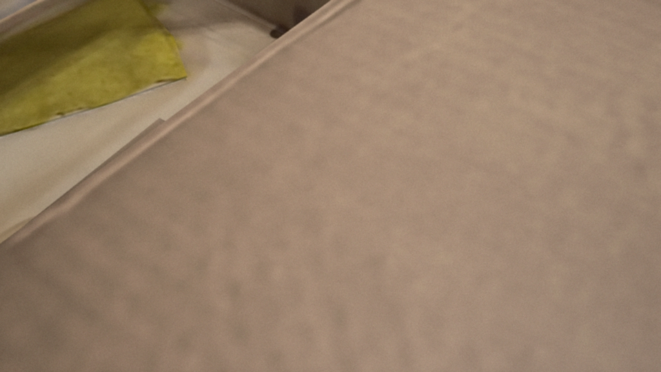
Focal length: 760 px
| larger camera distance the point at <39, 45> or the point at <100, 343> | The point at <39, 45> |
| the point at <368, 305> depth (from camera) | 156 millimeters |
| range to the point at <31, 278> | 165 millimeters |
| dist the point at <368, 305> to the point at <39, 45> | 509 millimeters |
